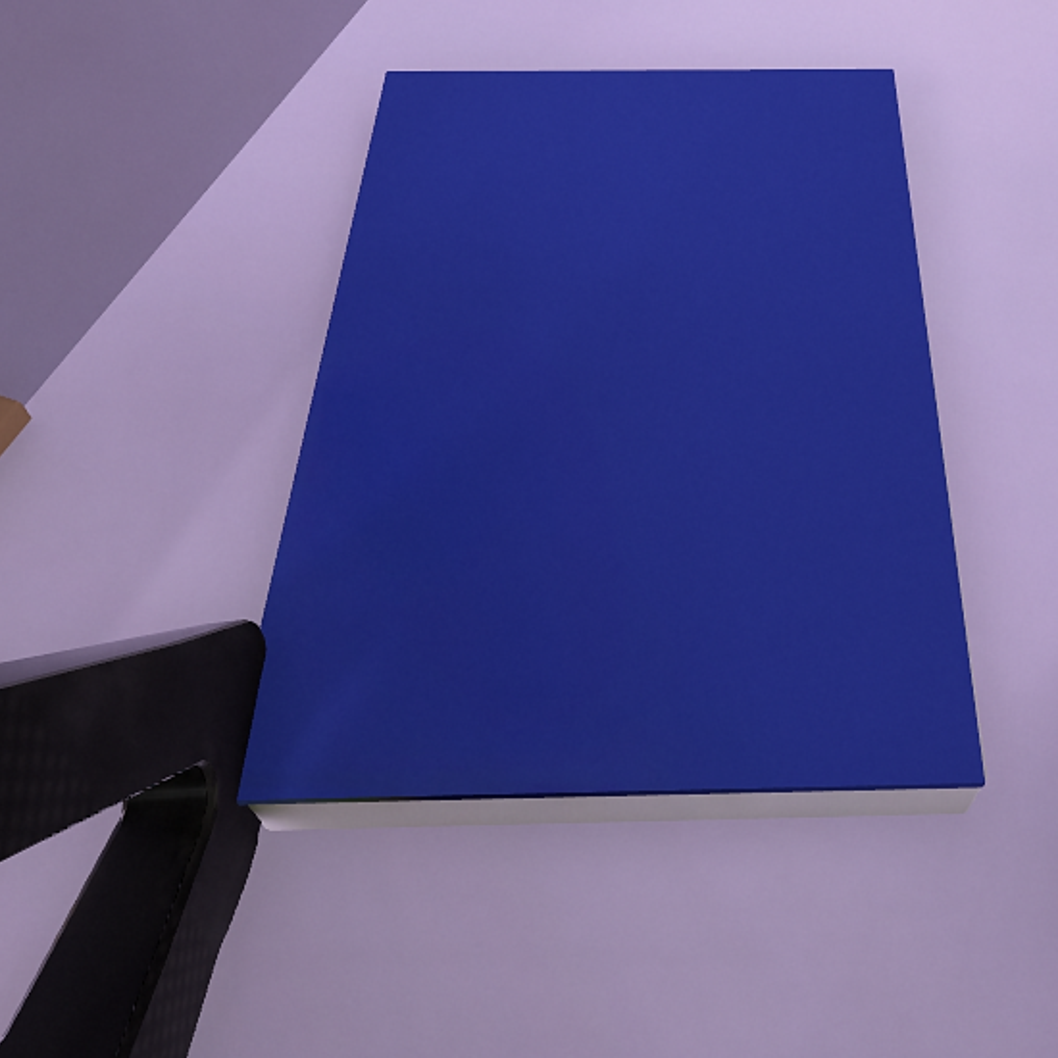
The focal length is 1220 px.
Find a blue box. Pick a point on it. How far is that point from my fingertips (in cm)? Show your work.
Where the fingertips would meet: at (728, 677), depth: about 10.7 cm
Blue box: at (728, 483), depth: about 11.6 cm
Forward = object depth - fingertip depth = 11.6 - 10.7 = 0.9 cm
Right of the fingertips: about 0.0 cm
Down from the fingertips: about -1.7 cm
Straight-line distance = sqrt(forward^2 + right^2 + down^2) = sqrt(0.9^2 + 0.0^2 + (-1.7)^2) = 1.9 cm
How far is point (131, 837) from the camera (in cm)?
9.2
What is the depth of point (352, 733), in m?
0.101
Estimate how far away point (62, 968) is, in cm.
8.5
